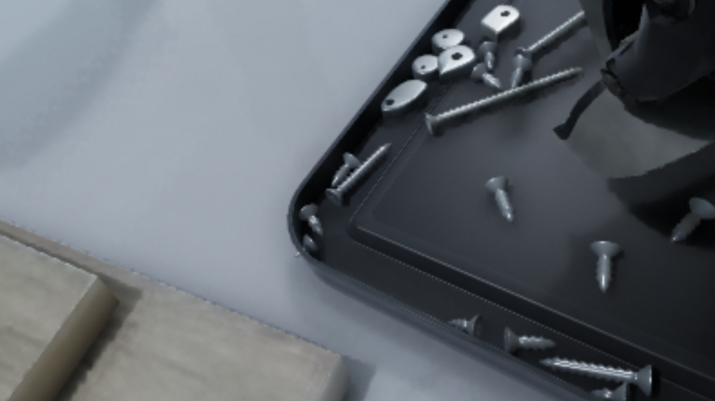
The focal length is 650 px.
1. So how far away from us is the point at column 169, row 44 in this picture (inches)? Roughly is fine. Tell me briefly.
Roughly 10 in.
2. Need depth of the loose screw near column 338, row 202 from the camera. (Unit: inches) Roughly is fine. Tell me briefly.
The loose screw near column 338, row 202 sits about 7 in away.
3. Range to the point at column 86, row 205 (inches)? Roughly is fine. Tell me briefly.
9 in or so.
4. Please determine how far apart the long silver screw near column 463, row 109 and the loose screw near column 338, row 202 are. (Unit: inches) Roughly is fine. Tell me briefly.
Around 2 in, point to point.
